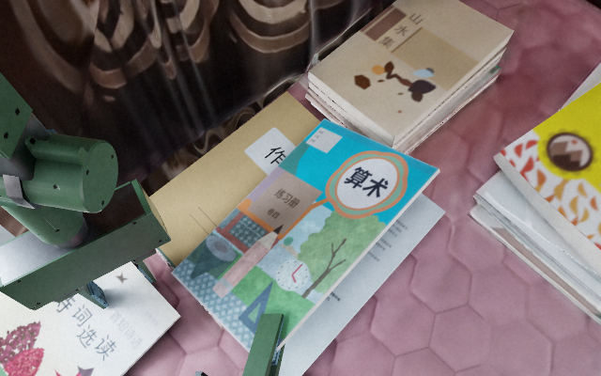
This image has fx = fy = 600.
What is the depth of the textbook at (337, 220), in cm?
63.6
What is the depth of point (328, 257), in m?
0.607
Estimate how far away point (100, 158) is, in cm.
42.9
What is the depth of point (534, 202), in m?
0.701
